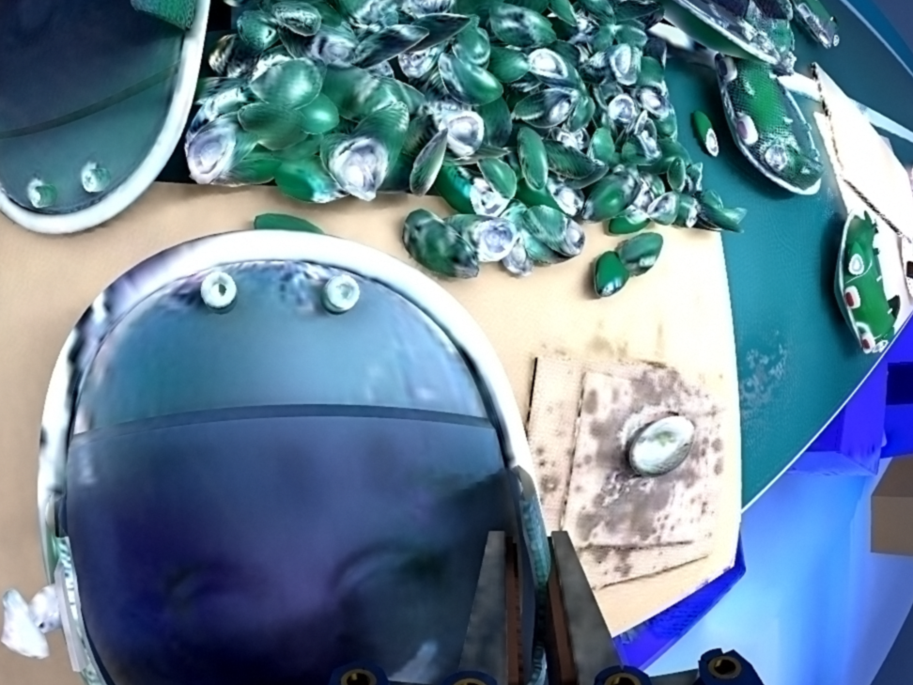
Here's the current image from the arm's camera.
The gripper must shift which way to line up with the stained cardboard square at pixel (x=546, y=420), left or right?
Right

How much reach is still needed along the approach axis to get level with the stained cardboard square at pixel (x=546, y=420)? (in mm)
About 117 mm

